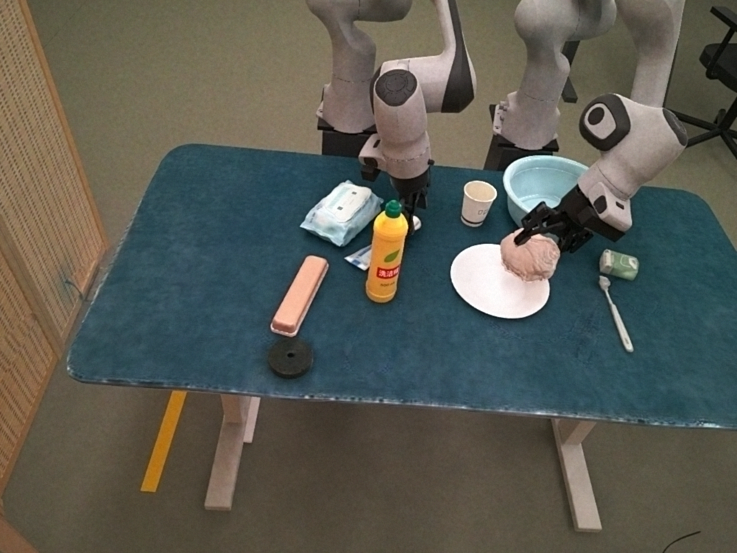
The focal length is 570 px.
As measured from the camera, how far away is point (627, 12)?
0.989 meters

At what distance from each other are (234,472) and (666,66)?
4.707ft

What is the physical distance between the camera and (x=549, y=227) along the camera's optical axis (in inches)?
41.95

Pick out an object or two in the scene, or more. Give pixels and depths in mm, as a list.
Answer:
- yellow bottle [389, 257]: 1046 mm
- wet wipes pack [342, 212]: 1219 mm
- dark round disc [281, 354]: 1018 mm
- paper cup [478, 191]: 1324 mm
- pink long case [312, 267]: 1163 mm

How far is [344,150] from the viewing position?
157.9 centimetres

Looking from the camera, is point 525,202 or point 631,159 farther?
point 525,202

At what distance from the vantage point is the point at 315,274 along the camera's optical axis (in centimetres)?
114.9

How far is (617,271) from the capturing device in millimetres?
1247

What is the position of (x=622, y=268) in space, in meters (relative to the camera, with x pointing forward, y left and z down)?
(1.239, -0.556, -0.018)

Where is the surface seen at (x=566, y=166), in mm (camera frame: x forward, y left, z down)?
(1385, -483, -268)

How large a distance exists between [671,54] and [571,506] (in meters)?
1.239

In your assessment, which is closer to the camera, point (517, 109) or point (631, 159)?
point (631, 159)

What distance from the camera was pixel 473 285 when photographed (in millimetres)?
1197

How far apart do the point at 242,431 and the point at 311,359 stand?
794 millimetres

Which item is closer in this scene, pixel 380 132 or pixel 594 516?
pixel 380 132

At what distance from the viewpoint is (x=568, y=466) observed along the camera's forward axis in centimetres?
171.2

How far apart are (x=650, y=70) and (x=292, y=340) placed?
82.6 centimetres

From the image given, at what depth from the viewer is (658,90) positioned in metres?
1.040
